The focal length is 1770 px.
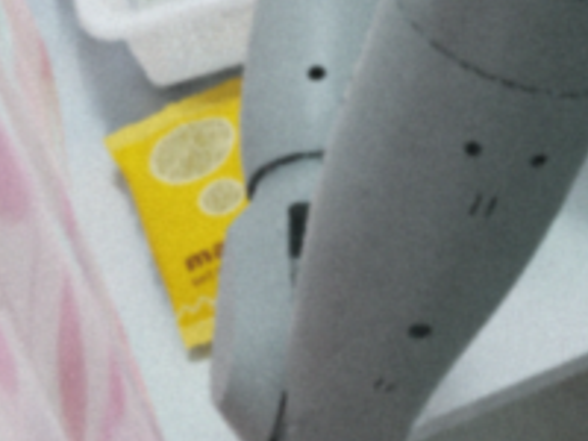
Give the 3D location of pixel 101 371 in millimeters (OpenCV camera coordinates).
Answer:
(-75, 59, 689)

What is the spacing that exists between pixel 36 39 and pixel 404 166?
437 millimetres

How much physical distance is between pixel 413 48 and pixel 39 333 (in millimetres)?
220

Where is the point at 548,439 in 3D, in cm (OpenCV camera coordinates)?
(29.3, 25.2, 203.1)

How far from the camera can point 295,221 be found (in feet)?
3.301

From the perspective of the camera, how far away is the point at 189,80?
57.05 inches

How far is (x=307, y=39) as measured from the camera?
1042 millimetres

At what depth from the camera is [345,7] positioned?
1.054m

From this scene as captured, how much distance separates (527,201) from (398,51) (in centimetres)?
9.0

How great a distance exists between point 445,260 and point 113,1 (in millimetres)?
690

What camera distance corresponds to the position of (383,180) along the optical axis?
78.5 cm

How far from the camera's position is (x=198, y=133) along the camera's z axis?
4.478 feet

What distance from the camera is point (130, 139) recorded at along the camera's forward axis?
54.35 inches

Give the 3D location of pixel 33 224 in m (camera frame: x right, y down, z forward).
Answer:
(-0.091, 0.002, 0.619)

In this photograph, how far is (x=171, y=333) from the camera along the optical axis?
51.12 inches

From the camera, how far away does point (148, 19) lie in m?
1.348
